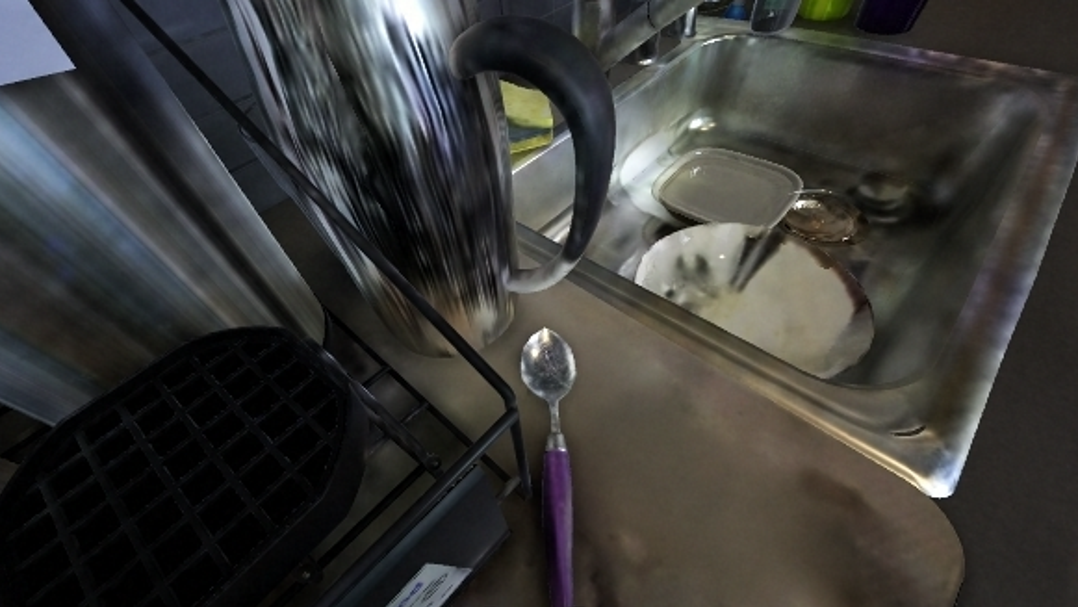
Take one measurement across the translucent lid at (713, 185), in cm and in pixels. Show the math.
True span ~ 16.1 cm
Endpoints: (662, 171), (790, 208)
Apparent span = sqrt((790 - 662)**2 + (208 - 171)**2) = 133 px
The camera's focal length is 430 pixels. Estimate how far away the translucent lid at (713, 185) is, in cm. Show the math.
Distance = focal length * true span / apparent span = 430 * 16.1 / 133 = 52.1 cm
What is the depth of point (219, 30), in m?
0.341
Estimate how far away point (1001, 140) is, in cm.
46.0
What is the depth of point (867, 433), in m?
0.241
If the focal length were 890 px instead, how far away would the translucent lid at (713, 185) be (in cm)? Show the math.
Distance = focal length * true span / apparent span = 890 * 16.1 / 133 = 107.7 cm
